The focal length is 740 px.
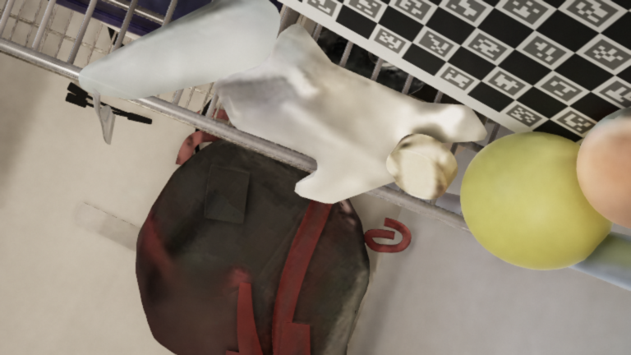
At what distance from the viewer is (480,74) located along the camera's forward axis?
37.2cm

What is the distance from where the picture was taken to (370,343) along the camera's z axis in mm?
1066

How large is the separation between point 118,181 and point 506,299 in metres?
0.631

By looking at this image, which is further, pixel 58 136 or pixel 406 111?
pixel 58 136

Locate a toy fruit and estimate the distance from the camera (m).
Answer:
[520,179], 0.360 m

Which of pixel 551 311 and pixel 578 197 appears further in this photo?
pixel 551 311

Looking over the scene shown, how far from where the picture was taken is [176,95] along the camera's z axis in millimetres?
415

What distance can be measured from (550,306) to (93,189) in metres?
0.718

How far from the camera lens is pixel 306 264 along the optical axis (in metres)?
1.001

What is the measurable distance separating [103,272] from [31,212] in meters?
0.137

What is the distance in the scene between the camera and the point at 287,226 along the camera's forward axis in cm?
101.7

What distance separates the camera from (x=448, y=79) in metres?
0.391

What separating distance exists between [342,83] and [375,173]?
0.178 ft

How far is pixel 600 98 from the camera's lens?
341mm

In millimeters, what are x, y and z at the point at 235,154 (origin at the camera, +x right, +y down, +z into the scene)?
(-110, -32, 1017)

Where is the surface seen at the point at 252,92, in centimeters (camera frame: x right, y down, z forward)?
(-3.4, -4.7, 40.6)

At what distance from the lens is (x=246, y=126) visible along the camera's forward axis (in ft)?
1.336

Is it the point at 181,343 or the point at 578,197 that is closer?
the point at 578,197
